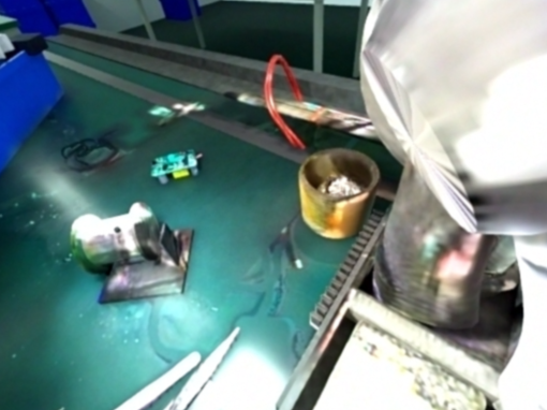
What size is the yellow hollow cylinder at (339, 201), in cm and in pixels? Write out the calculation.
True size ≈ 9.7 cm
Opposite edges: (339, 148), (339, 238)
Size in pixels = 238 - 148 = 90 px
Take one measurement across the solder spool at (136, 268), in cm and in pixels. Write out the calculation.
True size ≈ 8.3 cm
Opposite edges: (129, 214), (140, 299)
Size in pixels = √((140 - 129)² + (299 - 214)²) = 86 px
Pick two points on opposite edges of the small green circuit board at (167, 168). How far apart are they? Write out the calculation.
True size ≈ 6.5 cm
Opposite edges: (151, 172), (198, 161)
Size in pixels = √((198 - 151)² + (172 - 161)²) = 48 px
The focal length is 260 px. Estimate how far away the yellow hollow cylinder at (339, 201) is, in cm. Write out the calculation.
Distance = focal length × true size / size in pixels = 260 × 9.7 / 90 = 28.0 cm
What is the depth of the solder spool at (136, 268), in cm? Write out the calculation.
Distance = focal length × true size / size in pixels = 260 × 8.3 / 86 = 25.1 cm
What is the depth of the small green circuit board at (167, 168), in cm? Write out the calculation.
Distance = focal length × true size / size in pixels = 260 × 6.5 / 48 = 35.2 cm
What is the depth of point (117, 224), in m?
0.245
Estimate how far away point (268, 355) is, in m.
0.214
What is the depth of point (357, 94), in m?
0.450
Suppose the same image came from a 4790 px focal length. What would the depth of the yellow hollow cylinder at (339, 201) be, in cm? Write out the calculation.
Distance = focal length × true size / size in pixels = 4790 × 9.7 / 90 = 516.3 cm
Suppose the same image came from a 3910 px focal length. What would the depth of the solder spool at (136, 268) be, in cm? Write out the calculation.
Distance = focal length × true size / size in pixels = 3910 × 8.3 / 86 = 377.4 cm
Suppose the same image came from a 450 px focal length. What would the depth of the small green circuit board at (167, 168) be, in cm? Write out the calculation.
Distance = focal length × true size / size in pixels = 450 × 6.5 / 48 = 60.9 cm
